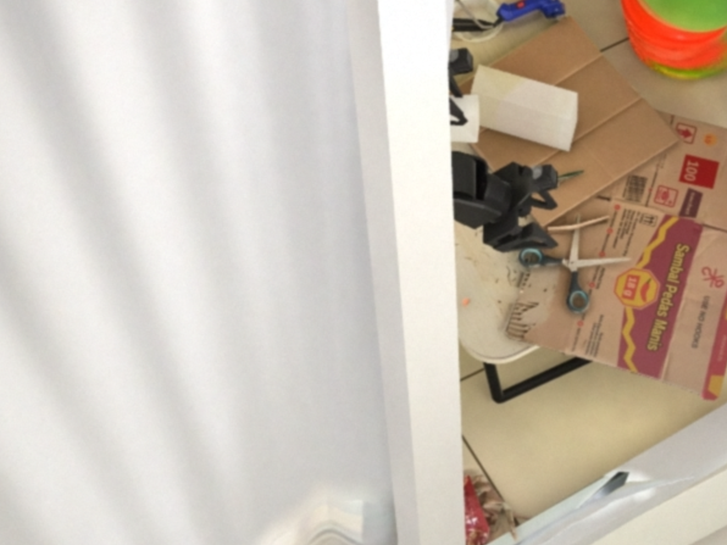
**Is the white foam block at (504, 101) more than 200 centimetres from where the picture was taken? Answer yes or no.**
Yes

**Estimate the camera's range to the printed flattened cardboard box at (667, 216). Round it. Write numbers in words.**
Three hundred eighty-five centimetres

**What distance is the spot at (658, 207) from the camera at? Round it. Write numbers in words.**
Three hundred eighty-six centimetres

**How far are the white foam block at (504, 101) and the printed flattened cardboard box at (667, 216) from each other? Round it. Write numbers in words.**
Twenty-eight centimetres

